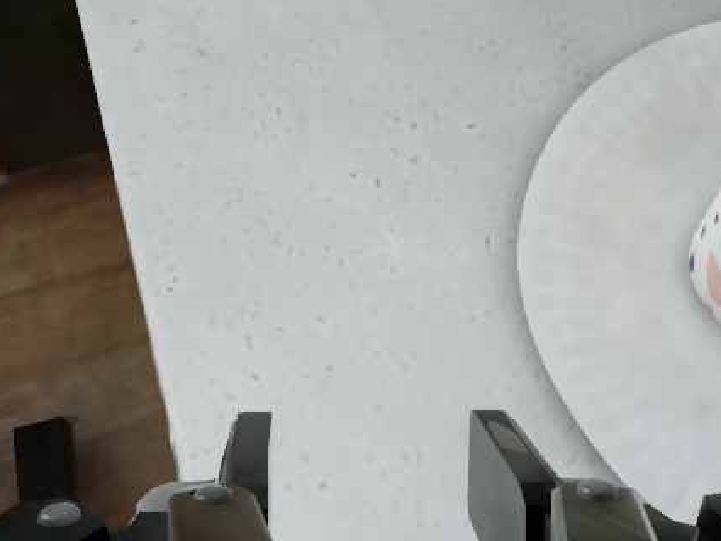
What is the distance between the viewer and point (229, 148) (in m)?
0.320

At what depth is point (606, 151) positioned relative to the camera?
0.311 meters

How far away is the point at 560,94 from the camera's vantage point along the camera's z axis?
1.095 feet

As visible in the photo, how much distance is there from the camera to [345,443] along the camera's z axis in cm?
27.3

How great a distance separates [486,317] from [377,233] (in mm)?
51

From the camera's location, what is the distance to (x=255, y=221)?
307 millimetres

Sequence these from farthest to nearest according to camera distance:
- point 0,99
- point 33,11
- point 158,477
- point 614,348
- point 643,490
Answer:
point 158,477
point 0,99
point 33,11
point 614,348
point 643,490

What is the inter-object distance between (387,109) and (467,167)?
4.1cm

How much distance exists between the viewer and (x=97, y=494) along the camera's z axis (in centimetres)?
114.6

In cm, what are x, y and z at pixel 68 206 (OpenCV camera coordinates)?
(-49.3, -10.9, 133.8)

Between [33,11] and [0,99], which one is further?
[0,99]

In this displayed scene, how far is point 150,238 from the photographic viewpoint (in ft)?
0.993

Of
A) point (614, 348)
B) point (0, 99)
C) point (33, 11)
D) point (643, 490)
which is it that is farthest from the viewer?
point (0, 99)

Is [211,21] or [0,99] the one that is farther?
[0,99]

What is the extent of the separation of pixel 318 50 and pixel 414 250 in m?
0.101

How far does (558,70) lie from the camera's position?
33.9cm

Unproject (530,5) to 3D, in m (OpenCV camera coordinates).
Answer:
(0.072, -0.114, 0.353)

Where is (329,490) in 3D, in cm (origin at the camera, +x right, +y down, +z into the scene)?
(-1.0, 7.2, 26.6)

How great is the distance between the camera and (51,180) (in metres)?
1.358

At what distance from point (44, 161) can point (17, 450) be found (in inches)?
17.20

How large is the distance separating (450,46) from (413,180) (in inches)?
2.65

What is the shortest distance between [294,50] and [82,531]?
10.81 inches
